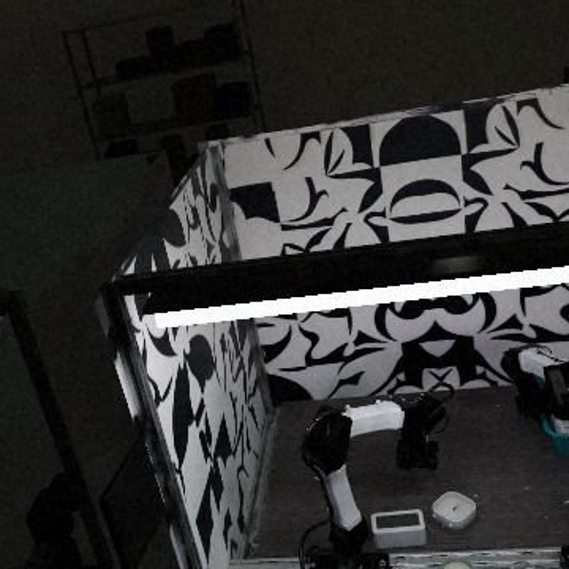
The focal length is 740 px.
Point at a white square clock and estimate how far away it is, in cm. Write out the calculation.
Position in the image: (454, 512)
Edges: (441, 497), (468, 524)
Apparent size = sqrt((468 - 441)**2 + (524 - 497)**2) = 38 px
Physical size ~ 9.7 cm
Depth = focal length * physical size / apparent size = 740 * 9.7 / 38 = 188.9 cm
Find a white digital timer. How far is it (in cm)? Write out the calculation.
Position in the image: (413, 525)
Edges: (373, 531), (424, 526)
Apparent size = sqrt((424 - 373)**2 + (531 - 526)**2) = 51 px
Physical size ~ 13.0 cm
Depth = focal length * physical size / apparent size = 740 * 13.0 / 51 = 188.6 cm
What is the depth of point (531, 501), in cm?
194.9
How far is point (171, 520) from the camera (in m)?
1.52
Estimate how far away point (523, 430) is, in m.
2.21
